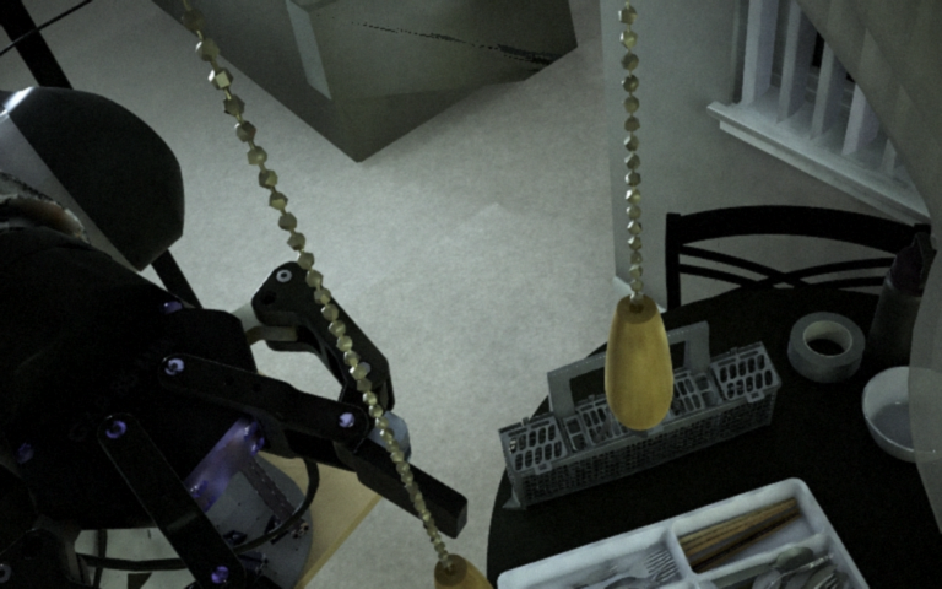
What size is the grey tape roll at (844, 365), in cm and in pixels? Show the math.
Physical span ≈ 12.9 cm
Edge pixels: (820, 382), (832, 313)
Span in pixels = sqrt((832 - 820)^2 + (382 - 313)^2) = 70 px
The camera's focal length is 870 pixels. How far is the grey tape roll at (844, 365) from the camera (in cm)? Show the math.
Depth = focal length * physical span / span in pixels = 870 * 12.9 / 70 = 160.3 cm
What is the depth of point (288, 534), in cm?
118.0
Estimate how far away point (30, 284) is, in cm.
26.8
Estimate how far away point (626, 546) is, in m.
1.35
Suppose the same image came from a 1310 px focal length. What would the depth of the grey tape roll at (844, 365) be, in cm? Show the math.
Depth = focal length * physical span / span in pixels = 1310 * 12.9 / 70 = 241.4 cm
